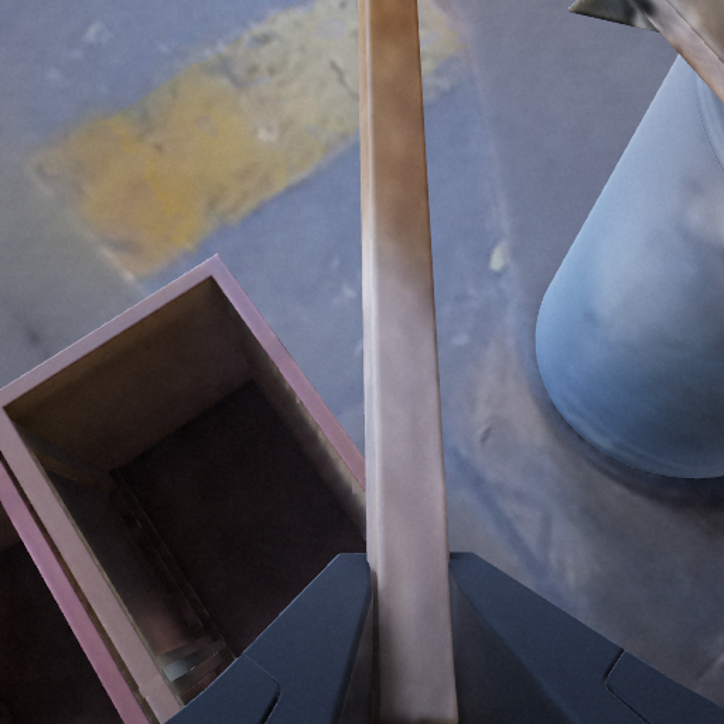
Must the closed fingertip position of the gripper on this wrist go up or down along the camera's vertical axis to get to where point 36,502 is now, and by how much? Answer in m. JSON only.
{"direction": "down", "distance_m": 0.025}

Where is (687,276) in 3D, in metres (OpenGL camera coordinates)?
(0.184, 0.048, -0.453)

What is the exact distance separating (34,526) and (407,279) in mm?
256

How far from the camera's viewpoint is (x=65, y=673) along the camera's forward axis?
478mm

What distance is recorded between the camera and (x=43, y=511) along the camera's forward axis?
32.2 centimetres

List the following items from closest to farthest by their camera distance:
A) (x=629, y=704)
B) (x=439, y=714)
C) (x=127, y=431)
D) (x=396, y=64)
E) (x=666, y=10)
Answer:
(x=629, y=704) < (x=439, y=714) < (x=396, y=64) < (x=666, y=10) < (x=127, y=431)

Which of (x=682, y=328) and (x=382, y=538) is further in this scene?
(x=682, y=328)

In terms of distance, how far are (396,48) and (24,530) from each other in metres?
0.260

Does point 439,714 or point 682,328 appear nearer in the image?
point 439,714

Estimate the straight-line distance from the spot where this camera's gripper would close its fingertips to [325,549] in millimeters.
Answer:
405

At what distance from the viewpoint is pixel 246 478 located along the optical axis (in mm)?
517

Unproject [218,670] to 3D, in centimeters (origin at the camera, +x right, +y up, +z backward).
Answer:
(-8.3, -17.8, -46.4)

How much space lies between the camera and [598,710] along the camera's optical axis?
6.4 centimetres

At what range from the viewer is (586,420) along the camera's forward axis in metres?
0.704

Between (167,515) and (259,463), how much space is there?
0.216ft

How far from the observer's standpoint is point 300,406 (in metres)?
0.373

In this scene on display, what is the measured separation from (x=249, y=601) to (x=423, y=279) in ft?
1.360

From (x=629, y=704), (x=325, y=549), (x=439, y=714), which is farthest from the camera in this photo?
(x=325, y=549)

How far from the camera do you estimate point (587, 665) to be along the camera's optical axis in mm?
72

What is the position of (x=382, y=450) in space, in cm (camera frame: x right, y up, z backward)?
(0.3, -1.2, -10.5)

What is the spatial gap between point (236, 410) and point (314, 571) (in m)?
0.116

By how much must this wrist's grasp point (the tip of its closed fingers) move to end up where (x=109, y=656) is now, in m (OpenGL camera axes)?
(-0.101, -0.081, -0.196)

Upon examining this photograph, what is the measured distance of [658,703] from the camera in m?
0.065

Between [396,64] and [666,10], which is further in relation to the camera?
[666,10]

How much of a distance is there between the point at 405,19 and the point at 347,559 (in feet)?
0.306

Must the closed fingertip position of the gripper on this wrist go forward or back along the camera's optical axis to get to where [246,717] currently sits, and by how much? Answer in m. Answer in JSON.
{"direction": "back", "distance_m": 0.047}

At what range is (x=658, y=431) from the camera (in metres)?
0.623
